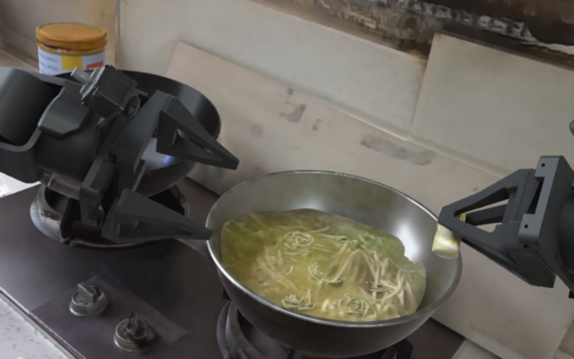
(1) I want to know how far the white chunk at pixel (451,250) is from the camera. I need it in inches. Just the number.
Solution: 17.7
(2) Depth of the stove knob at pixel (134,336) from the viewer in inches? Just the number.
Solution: 27.4
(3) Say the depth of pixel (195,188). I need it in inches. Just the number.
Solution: 41.0
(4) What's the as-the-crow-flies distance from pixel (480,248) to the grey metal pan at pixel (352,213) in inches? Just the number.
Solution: 14.8
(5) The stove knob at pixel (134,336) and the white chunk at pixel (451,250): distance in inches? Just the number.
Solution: 16.4
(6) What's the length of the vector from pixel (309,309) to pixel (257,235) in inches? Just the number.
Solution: 5.5
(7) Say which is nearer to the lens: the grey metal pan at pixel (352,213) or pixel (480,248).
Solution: pixel (480,248)
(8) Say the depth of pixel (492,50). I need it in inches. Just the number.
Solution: 28.9
